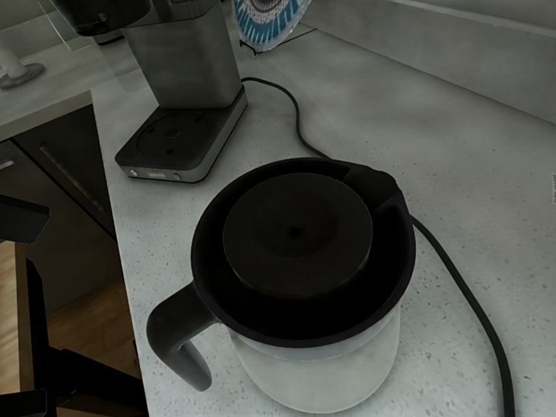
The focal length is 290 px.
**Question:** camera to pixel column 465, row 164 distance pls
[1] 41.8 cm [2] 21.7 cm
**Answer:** 1

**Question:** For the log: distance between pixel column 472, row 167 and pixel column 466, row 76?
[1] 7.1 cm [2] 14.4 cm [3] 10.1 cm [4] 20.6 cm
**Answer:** 4

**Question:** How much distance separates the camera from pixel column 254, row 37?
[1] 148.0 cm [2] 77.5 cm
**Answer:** 2

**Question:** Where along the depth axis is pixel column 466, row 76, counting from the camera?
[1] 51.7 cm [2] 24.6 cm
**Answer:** 1

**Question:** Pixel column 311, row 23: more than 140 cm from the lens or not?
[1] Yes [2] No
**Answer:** 2

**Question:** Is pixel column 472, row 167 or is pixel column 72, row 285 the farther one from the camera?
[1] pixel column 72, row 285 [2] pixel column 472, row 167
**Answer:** 1

